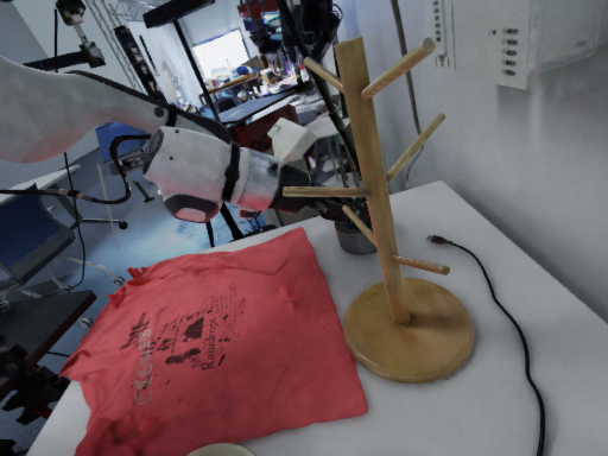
Camera distance of the wooden mug tree located at 436,323? approximately 393 millimetres
Would you say pixel 501,55 or the red shirt located at 266,325 is farther from the camera? the red shirt located at 266,325
Tell which is farther away: pixel 160,416 or pixel 149,342. pixel 149,342
